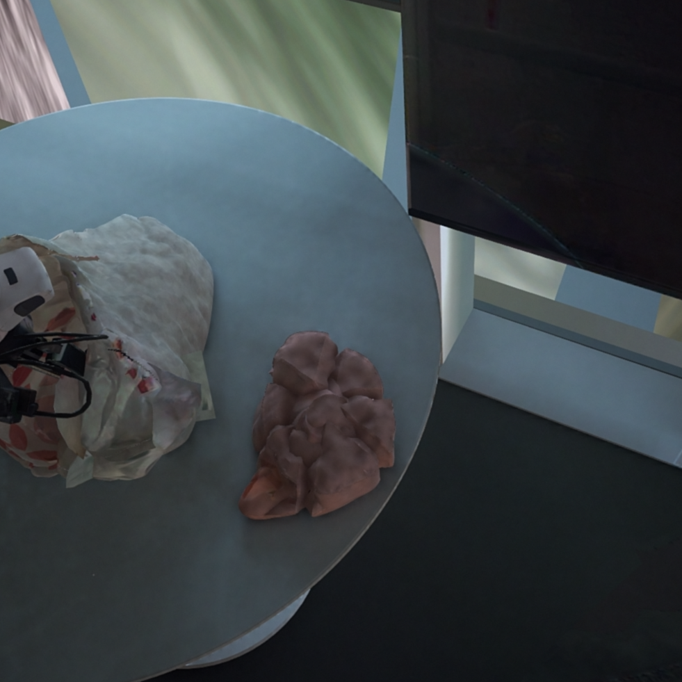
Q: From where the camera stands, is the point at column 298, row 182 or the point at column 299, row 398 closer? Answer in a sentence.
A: That would be the point at column 299, row 398.
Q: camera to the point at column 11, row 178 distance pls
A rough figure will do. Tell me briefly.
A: 61 inches.
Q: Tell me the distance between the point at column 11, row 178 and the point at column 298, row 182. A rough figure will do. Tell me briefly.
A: roughly 19 inches
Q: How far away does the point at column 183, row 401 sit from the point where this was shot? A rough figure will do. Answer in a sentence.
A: It's roughly 44 inches from the lens.
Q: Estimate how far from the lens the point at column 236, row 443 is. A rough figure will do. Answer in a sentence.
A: I'd say 48 inches.
